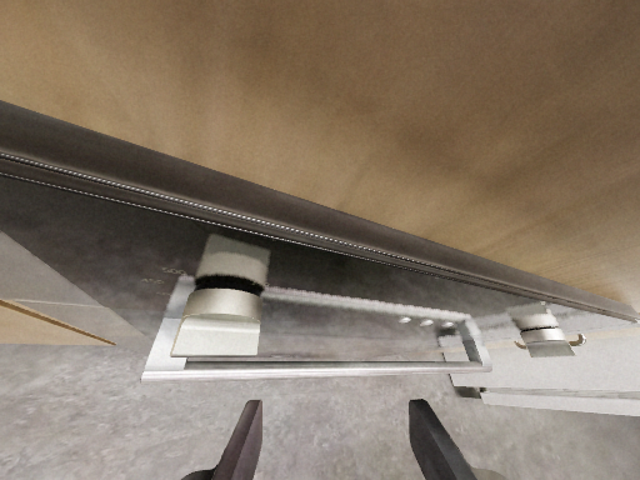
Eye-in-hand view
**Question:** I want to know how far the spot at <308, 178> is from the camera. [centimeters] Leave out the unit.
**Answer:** 8.1

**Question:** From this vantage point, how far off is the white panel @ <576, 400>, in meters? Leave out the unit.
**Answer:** 0.647

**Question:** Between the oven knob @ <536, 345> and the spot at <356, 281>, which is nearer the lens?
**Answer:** spot at <356, 281>

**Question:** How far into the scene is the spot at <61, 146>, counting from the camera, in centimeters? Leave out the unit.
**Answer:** 5.5

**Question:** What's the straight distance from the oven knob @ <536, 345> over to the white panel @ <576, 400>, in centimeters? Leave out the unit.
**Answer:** 79.3

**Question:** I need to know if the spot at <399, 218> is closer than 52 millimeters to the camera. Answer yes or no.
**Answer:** no

